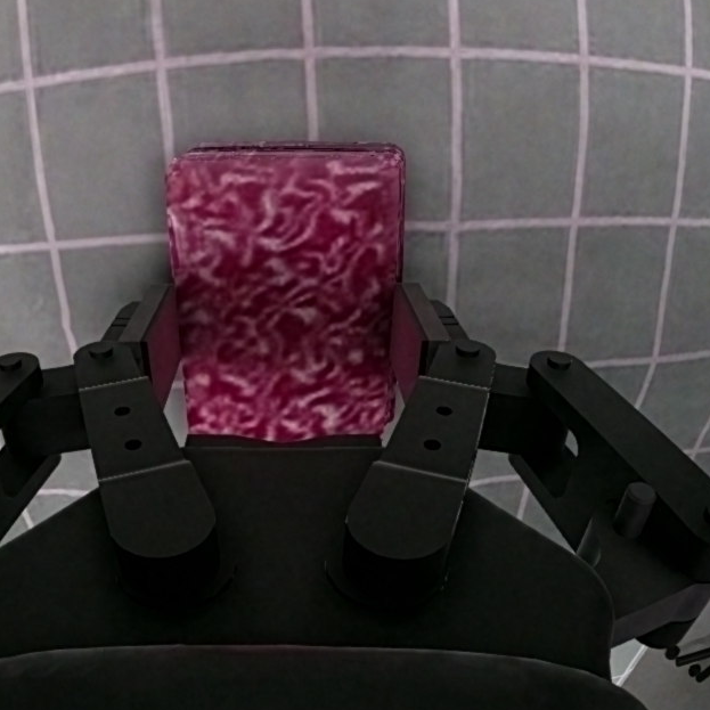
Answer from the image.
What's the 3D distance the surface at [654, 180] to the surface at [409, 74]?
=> 84 mm.
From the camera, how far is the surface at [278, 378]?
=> 158 mm.
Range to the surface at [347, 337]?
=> 155 mm.
